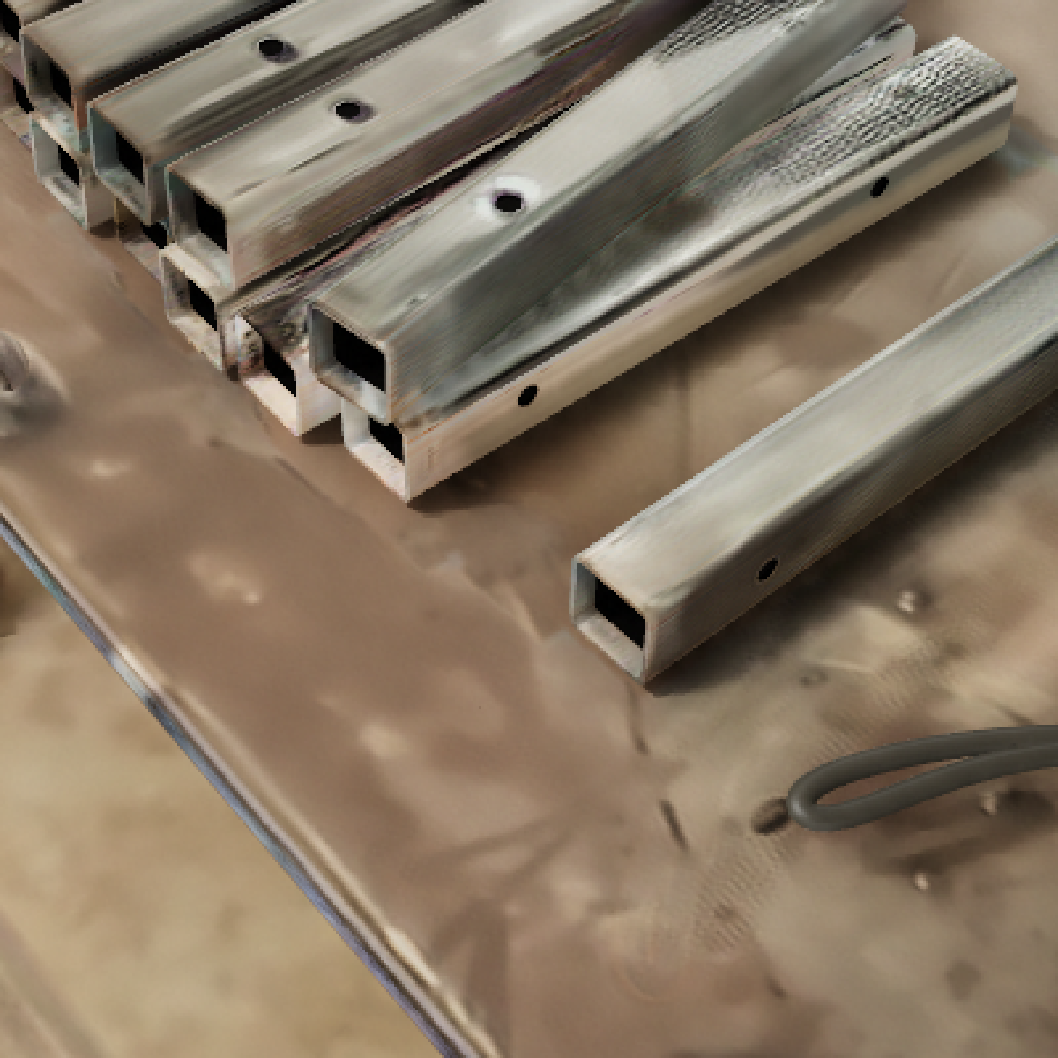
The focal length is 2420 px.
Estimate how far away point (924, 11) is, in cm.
42.5
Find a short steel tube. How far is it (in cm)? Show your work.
Location: (839, 458)
Endpoints: (850, 373), (927, 480)
Size in pixels = sqrt((927 - 850)^2 + (480 - 373)^2) = 132 px
Real size: about 2.0 cm
Depth = focal length * real size / size in pixels = 2420 * 2.0 / 132 = 36.7 cm
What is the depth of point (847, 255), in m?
0.387
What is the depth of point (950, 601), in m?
0.344
